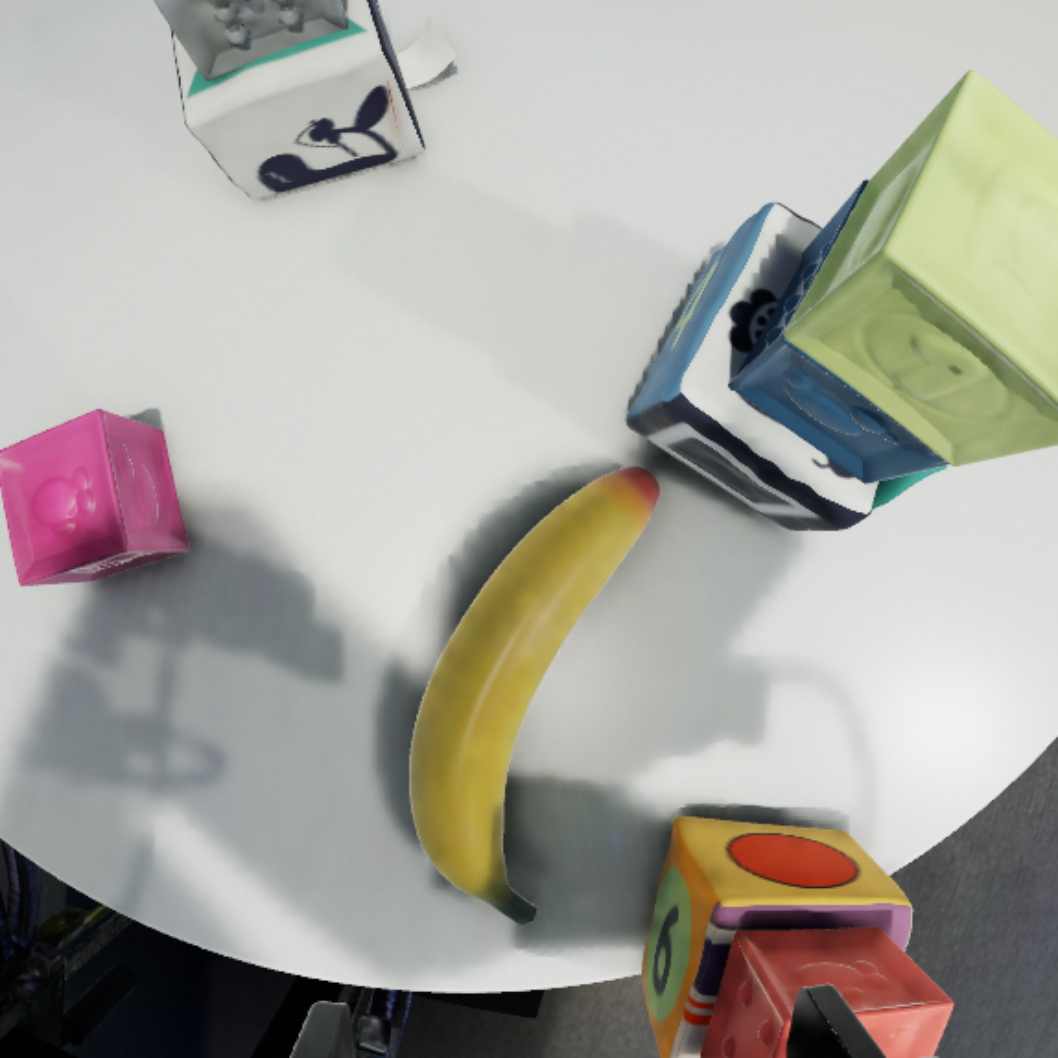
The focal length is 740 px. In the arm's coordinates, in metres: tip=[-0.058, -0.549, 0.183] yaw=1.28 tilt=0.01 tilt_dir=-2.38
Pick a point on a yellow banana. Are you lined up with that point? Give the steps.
Yellow banana: at (500, 636)
Where the gripper would land: (550, 785)
Error right in the image ≈ -0.019 m
Error up in the image ≈ 0.065 m
Image right, in the arm's axes = (cos(yaw), sin(yaw)) = (cos(1.28), sin(1.28)) = (0.287, 0.958)
Image up, in the arm's axes = (-sin(yaw), cos(yaw)) = (-0.958, 0.287)
Move = error right · image right + error up · image up = -0.019 · (0.287, 0.958) + 0.065 · (-0.958, 0.287) = (-0.068, 0.000) m
Goal = tip + move = (-0.058, -0.549) + (-0.068, 0.000) = (-0.126, -0.549) m
Distance to move = √((-0.068)² + 0.000²) = 0.068 m
Lined up (within 0.02 m)? 0.068 ≥ 0.02, so no
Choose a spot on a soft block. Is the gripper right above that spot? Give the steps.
Soft block: at (692, 399)
Where the gripper would land: (550, 785)
Error right in the image ≈ 0.038 m
Error up in the image ≈ 0.139 m
Image right, in the arm's axes = (cos(yaw), sin(yaw)) = (cos(1.28), sin(1.28)) = (0.287, 0.958)
Image up, in the arm's axes = (-sin(yaw), cos(yaw)) = (-0.958, 0.287)
Move = error right · image right + error up · image up = 0.038 · (0.287, 0.958) + 0.139 · (-0.958, 0.287) = (-0.122, 0.076) m
Goal = tip + move = (-0.058, -0.549) + (-0.122, 0.076) = (-0.180, -0.473) m
Distance to move = √((-0.122)² + 0.076²) = 0.144 m
Lined up (within 0.02 m)? 0.144 ≥ 0.02, so no
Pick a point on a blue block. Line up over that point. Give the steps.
Blue block: at (830, 410)
Where the gripper would land: (550, 785)
Error right in the image ≈ 0.070 m
Error up in the image ≈ 0.132 m
Image right, in the arm's axes = (cos(yaw), sin(yaw)) = (cos(1.28), sin(1.28)) = (0.287, 0.958)
Image up, in the arm's axes = (-sin(yaw), cos(yaw)) = (-0.958, 0.287)
Move = error right · image right + error up · image up = 0.070 · (0.287, 0.958) + 0.132 · (-0.958, 0.287) = (-0.106, 0.105) m
Goal = tip + move = (-0.058, -0.549) + (-0.106, 0.105) = (-0.164, -0.444) m
Distance to move = √((-0.106)² + 0.105²) = 0.149 m
Lined up to begin with (within 0.02 m)? 0.149 ≥ 0.02, so no
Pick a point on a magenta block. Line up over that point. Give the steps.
Magenta block: at (91, 469)
Where the gripper would land: (550, 785)
Error right in the image ≈ -0.169 m
Error up in the image ≈ 0.122 m
Image right, in the arm's axes = (cos(yaw), sin(yaw)) = (cos(1.28), sin(1.28)) = (0.287, 0.958)
Image up, in the arm's axes = (-sin(yaw), cos(yaw)) = (-0.958, 0.287)
Move = error right · image right + error up · image up = -0.169 · (0.287, 0.958) + 0.122 · (-0.958, 0.287) = (-0.165, -0.127) m
Goal = tip + move = (-0.058, -0.549) + (-0.165, -0.127) = (-0.223, -0.676) m
Distance to move = √((-0.165)² + (-0.127)²) = 0.208 m
Lined up to begin with (within 0.02 m)? 0.208 ≥ 0.02, so no
